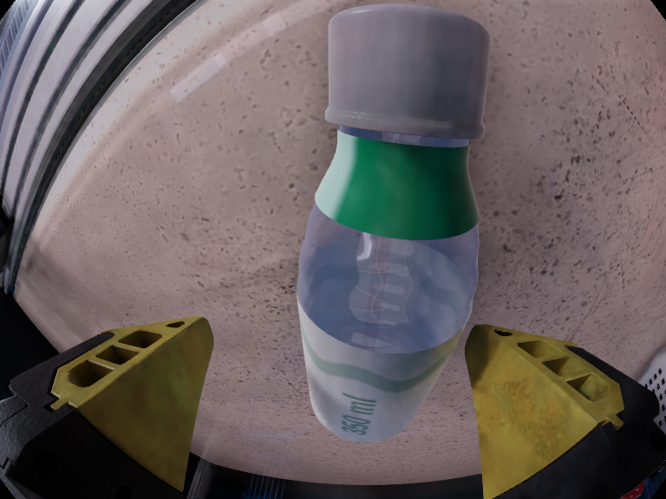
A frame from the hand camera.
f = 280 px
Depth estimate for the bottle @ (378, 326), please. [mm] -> 63
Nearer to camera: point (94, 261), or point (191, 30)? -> point (191, 30)
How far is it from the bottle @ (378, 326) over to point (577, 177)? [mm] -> 106
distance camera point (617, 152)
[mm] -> 71
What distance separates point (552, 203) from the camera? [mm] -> 91
